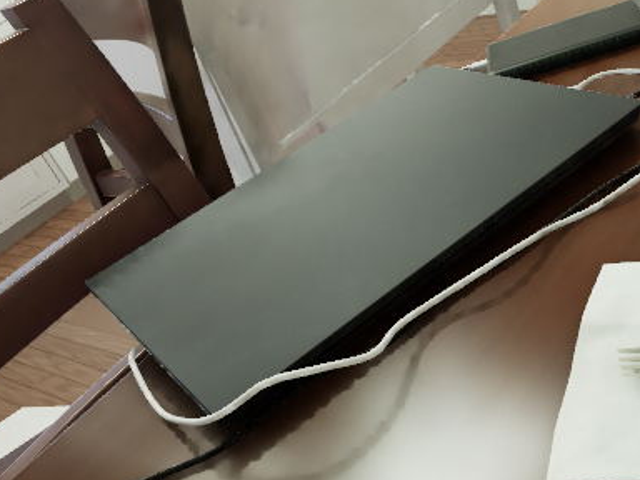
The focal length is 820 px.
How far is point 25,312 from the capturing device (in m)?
0.592

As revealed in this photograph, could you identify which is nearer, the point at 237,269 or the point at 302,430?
the point at 302,430

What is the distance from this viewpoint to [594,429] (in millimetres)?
318

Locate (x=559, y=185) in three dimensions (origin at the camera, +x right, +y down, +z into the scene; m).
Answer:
(0.149, -0.034, 0.497)

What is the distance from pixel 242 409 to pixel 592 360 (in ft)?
0.563

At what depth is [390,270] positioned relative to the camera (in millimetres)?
452

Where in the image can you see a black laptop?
[449, 140]

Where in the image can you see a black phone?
[639, 25]

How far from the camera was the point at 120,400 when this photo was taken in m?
0.495

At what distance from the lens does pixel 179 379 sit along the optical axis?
17.51 inches

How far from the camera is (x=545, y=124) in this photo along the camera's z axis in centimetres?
52.4

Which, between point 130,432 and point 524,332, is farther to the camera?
point 130,432

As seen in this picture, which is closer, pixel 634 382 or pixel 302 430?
pixel 634 382

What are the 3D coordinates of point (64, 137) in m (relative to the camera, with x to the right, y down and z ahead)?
(-0.183, -0.073, 0.629)

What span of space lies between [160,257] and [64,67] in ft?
0.546

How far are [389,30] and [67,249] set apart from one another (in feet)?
4.394

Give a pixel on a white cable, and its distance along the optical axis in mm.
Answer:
(612, 195), 454 mm

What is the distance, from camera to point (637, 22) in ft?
2.069

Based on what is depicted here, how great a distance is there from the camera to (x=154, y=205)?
2.155ft

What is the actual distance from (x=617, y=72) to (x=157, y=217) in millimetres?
364
